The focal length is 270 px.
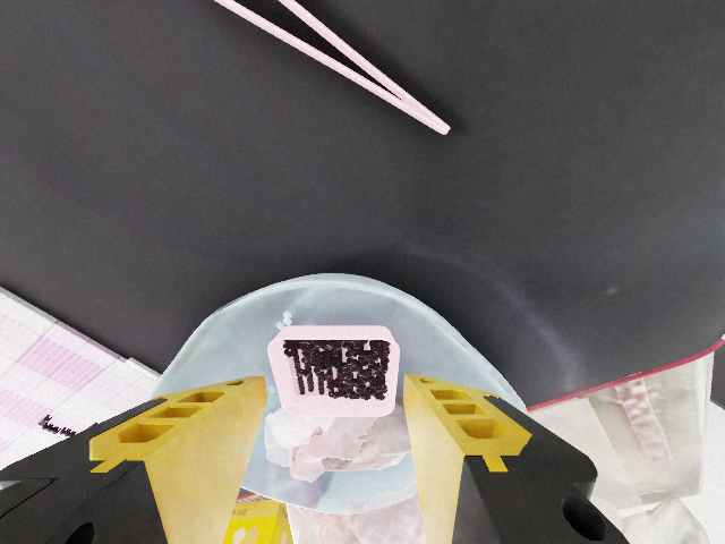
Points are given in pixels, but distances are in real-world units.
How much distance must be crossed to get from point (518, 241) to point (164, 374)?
13.0 cm

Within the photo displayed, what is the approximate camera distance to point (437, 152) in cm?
8.2

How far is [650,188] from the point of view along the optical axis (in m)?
0.088

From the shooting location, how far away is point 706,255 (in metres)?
0.100

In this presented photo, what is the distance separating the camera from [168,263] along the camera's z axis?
102mm

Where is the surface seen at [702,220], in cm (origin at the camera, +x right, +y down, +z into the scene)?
(11.7, -1.8, 9.3)

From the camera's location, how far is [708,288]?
108mm

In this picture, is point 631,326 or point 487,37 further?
point 631,326

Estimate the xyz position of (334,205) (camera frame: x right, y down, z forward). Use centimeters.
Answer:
(-0.9, -2.2, 9.1)

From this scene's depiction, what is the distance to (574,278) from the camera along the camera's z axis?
105 mm

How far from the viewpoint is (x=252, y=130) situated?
7.9 centimetres

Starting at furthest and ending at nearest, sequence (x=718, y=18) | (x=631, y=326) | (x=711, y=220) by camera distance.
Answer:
(x=631, y=326)
(x=711, y=220)
(x=718, y=18)

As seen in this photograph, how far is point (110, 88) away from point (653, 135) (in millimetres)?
154

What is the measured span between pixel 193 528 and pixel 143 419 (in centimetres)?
3.1

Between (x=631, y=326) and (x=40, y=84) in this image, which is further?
(x=631, y=326)

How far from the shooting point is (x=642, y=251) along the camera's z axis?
0.326 feet

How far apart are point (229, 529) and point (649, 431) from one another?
0.292m
